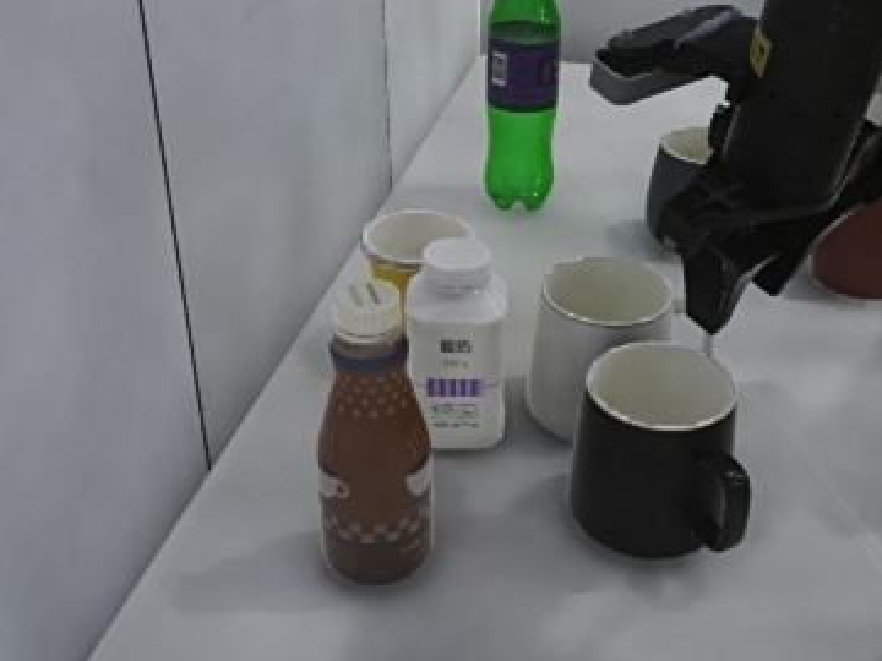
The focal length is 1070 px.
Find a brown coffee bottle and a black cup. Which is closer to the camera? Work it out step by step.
Brown coffee bottle: at (373, 412), depth ≈ 50.7 cm
Black cup: at (679, 485), depth ≈ 56.0 cm
Comparison: 50.7 < 56.0
Answer: brown coffee bottle
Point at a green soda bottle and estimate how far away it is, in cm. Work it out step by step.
Position in the image: (537, 52)
Edge pixels: (485, 77), (558, 79)
Span in the image = √((558 - 485)² + (79 - 77)²) = 73 px
Real span ≈ 6.0 cm
Distance from the camera = focal length · real span / span in the image = 1070 · 6.0 / 73 = 87.9 cm
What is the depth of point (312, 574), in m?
0.565
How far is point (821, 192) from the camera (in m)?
0.487
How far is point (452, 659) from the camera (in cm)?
52.3
